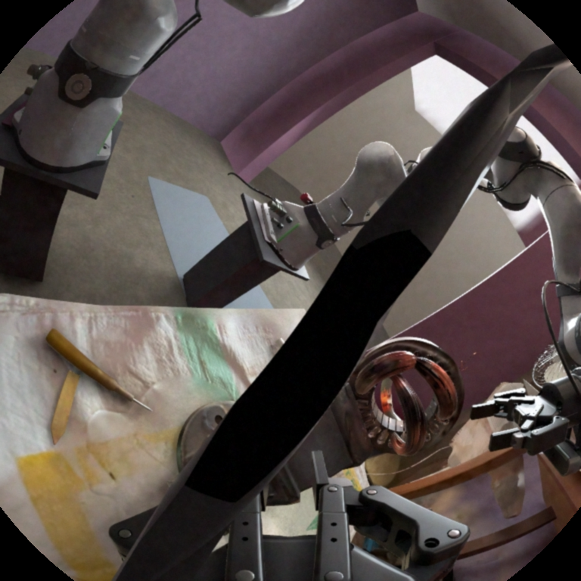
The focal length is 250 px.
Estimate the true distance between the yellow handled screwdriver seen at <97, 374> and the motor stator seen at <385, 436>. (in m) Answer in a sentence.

In the real scene, the yellow handled screwdriver seen at <97, 374> and the motor stator seen at <385, 436> are separated by 0.327 m, point to point.

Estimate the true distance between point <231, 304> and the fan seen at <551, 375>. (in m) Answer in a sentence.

In the real scene, point <231, 304> and the fan seen at <551, 375> are separated by 1.416 m, point to point.

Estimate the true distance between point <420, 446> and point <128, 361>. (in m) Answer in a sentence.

In the real scene, point <420, 446> and point <128, 361> are separated by 0.325 m, point to point.

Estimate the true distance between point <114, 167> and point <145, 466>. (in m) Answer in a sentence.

In the real scene, point <114, 167> and point <145, 466> are separated by 1.113 m, point to point.

